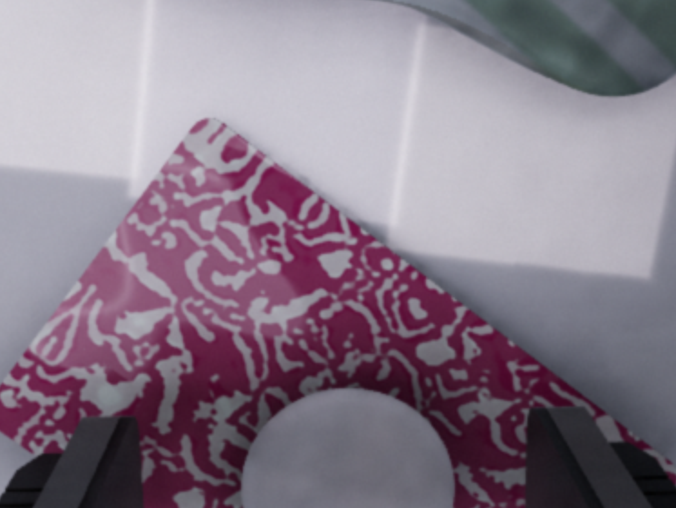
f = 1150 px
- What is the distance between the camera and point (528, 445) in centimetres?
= 15.4
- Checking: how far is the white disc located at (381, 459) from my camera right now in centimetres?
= 15.5
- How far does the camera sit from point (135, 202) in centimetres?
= 16.0
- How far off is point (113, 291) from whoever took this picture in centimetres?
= 16.1
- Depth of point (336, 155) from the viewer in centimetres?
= 15.9
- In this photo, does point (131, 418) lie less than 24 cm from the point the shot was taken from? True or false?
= True.
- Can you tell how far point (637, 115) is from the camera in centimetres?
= 15.9
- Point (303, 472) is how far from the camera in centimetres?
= 15.5
